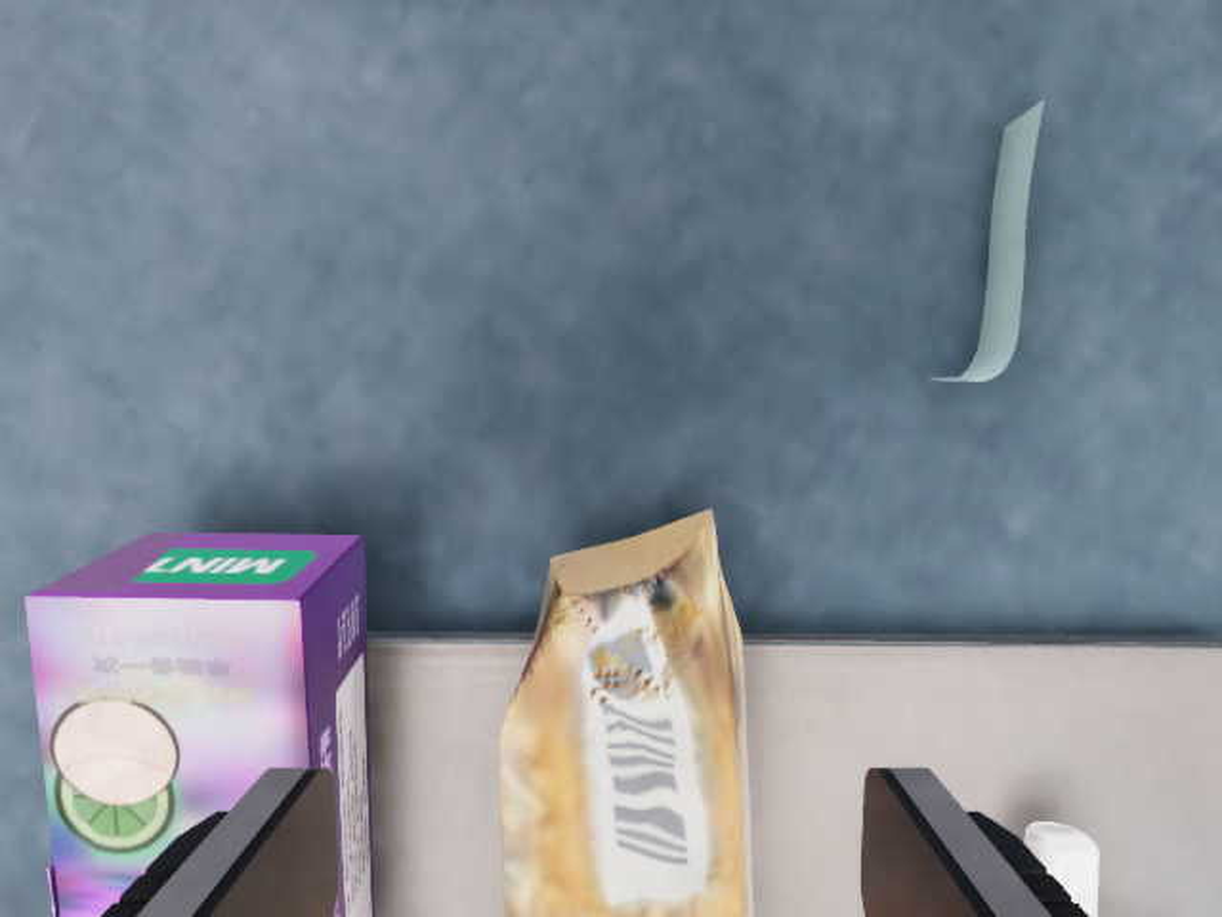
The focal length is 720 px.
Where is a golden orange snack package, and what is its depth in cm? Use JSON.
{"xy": [669, 757], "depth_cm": 15.0}
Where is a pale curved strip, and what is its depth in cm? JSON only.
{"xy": [1012, 191], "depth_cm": 17.6}
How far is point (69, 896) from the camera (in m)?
0.149
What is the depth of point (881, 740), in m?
0.187
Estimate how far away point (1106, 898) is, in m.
0.191
